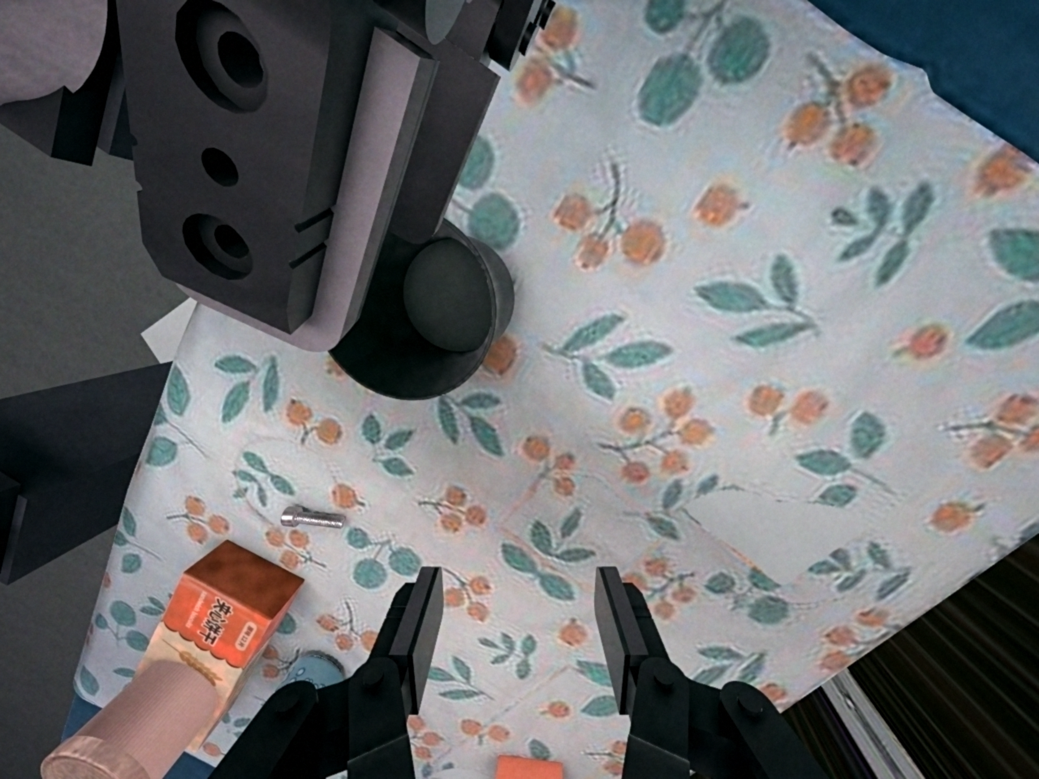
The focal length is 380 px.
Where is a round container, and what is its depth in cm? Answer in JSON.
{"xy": [178, 709], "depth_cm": 33.0}
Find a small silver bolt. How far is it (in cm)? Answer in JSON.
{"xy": [303, 518], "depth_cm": 32.9}
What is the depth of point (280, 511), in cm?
34.5
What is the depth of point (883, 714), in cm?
63.6
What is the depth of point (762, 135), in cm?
22.1
